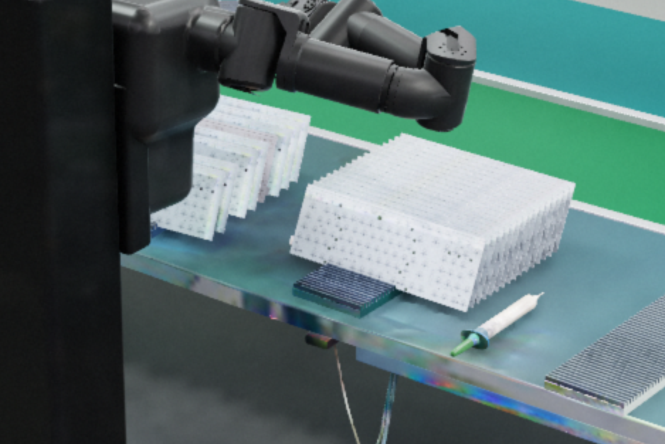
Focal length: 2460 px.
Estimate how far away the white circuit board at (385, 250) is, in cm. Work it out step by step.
Physical span ≈ 12.0 cm
Opposite edges: (377, 279), (398, 212)
Apparent span = √((398 - 377)² + (279 - 212)²) = 70 px
Depth = focal length · physical span / apparent span = 2460 · 12.0 / 70 = 421.7 cm
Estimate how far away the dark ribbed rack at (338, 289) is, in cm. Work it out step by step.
Physical span ≈ 15.2 cm
Opposite edges: (303, 277), (383, 304)
Apparent span = √((383 - 303)² + (304 - 277)²) = 84 px
Depth = focal length · physical span / apparent span = 2460 · 15.2 / 84 = 445.1 cm
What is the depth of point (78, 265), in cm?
384.4
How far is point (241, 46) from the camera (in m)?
3.777
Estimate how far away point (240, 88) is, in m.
3.803
